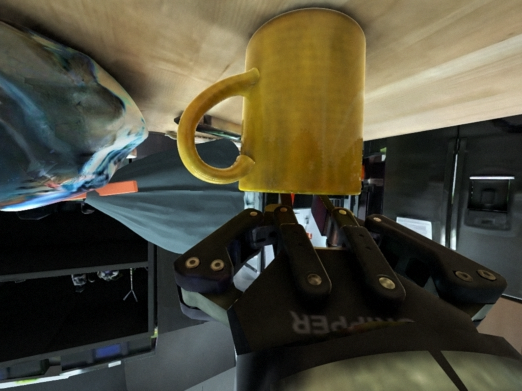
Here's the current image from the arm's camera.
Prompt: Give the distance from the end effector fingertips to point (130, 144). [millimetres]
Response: Roughly 165 millimetres

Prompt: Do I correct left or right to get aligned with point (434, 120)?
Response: Right

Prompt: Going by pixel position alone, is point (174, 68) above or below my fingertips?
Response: Above

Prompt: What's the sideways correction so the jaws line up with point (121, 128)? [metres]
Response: Left by 0.146 metres

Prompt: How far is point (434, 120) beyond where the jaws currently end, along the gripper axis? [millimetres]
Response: Roughly 148 millimetres

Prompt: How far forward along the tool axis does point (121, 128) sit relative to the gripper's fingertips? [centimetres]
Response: Roughly 1.6 centimetres

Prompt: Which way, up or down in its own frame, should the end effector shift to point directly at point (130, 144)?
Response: Up

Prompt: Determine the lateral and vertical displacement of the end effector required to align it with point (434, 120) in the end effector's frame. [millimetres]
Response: Right by 204 millimetres; up by 49 millimetres

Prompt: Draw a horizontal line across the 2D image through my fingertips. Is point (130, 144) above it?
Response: Yes

